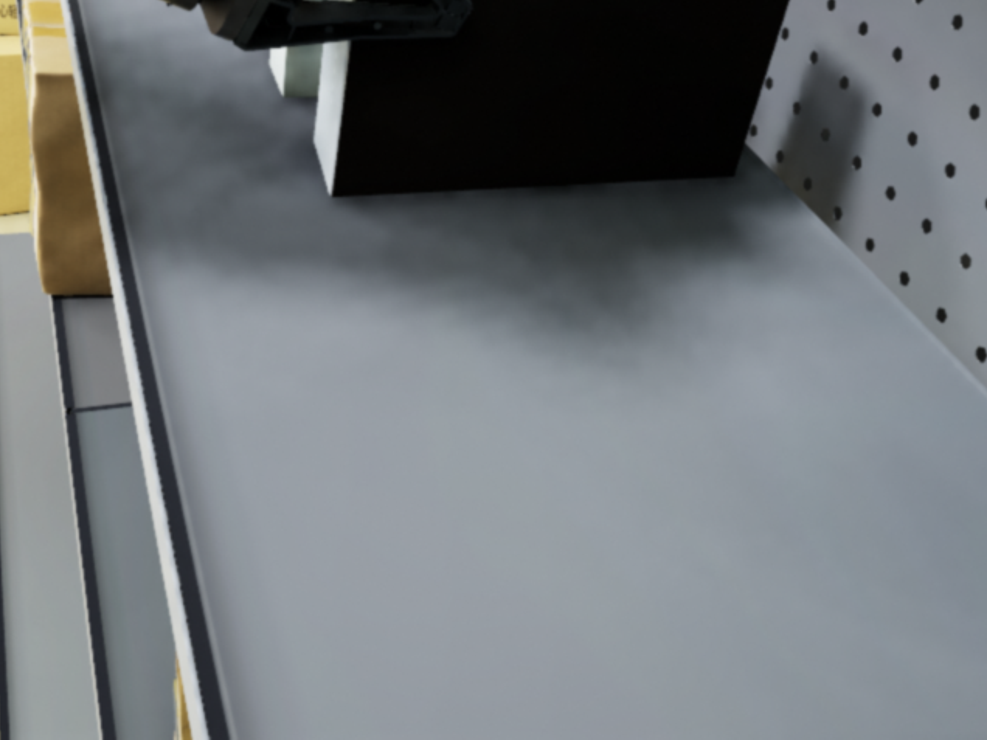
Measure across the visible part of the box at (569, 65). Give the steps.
True size ≈ 17.8 cm
Endpoints: (323, 55), (766, 73)
Size in the image = √((766 − 323)² + (73 − 55)²) = 443 px
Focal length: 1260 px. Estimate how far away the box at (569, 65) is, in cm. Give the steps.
Depth = focal length × true size / size in the image = 1260 × 17.8 / 443 = 50.6 cm
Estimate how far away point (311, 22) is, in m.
0.399
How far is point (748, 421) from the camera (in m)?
0.404
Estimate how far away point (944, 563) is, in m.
0.364
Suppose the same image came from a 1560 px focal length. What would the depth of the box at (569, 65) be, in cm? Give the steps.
Depth = focal length × true size / size in the image = 1560 × 17.8 / 443 = 62.7 cm
